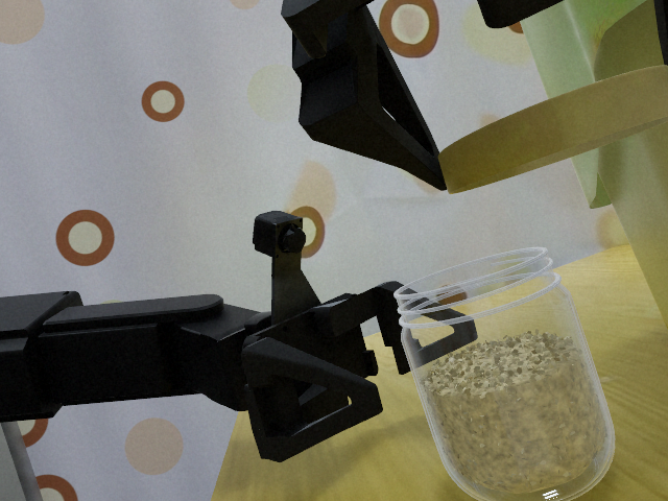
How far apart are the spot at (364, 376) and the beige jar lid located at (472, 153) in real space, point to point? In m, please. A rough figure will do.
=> 0.25
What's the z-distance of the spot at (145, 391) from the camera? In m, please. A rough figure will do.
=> 0.42
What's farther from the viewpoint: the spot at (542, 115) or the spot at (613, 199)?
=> spot at (613, 199)
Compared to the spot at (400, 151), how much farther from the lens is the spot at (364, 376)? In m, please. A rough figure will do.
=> 0.21
